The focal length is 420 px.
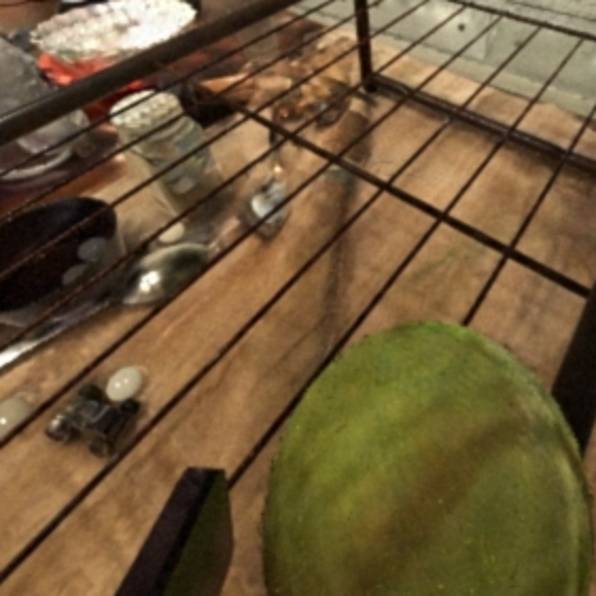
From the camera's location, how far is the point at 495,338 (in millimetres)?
276

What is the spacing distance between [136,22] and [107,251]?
1.158 feet

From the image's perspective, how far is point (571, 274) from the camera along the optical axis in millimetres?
277

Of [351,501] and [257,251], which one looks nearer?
[351,501]

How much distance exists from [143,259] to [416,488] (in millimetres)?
320

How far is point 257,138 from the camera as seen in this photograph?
416 mm

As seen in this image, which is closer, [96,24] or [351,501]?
[351,501]

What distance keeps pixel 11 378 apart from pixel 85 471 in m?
0.085

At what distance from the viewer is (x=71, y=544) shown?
29.6 centimetres

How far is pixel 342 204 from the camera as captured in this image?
0.344 meters

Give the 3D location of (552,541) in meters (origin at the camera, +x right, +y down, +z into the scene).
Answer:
(0.040, 0.035, 0.072)

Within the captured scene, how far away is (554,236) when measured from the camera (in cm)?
29.2

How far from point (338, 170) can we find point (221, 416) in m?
0.190

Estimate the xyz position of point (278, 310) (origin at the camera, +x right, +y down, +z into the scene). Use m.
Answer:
(-0.006, 0.000, 0.305)

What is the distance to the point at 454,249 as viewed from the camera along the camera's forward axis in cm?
31.0

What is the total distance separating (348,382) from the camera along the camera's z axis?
89 mm
